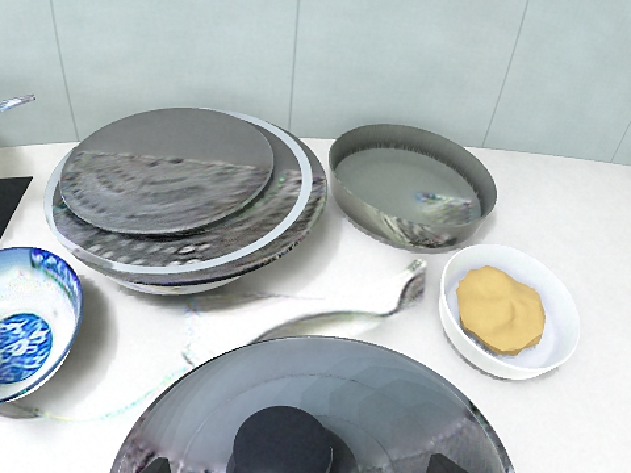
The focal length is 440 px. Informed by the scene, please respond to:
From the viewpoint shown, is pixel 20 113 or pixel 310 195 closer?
pixel 310 195

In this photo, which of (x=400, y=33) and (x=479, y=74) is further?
(x=479, y=74)

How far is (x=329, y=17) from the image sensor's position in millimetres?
477

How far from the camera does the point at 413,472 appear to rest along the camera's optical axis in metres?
0.199

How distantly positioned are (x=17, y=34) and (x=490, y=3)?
60.4 centimetres

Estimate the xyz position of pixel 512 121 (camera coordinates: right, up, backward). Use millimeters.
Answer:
(303, 175, -607)

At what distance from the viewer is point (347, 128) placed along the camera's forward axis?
59.0cm

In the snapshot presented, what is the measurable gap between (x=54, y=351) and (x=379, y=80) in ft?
1.592

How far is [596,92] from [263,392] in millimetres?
675

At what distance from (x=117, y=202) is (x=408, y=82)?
39.8cm

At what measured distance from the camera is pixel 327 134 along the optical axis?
0.594 m

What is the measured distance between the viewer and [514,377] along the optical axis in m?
0.332

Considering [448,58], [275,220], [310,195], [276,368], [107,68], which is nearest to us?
[276,368]

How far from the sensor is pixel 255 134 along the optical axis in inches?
17.67

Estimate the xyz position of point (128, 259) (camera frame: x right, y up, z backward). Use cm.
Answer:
(-14.5, -1.8, -31.6)

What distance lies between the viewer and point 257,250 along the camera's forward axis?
0.337m

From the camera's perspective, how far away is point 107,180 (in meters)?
0.368
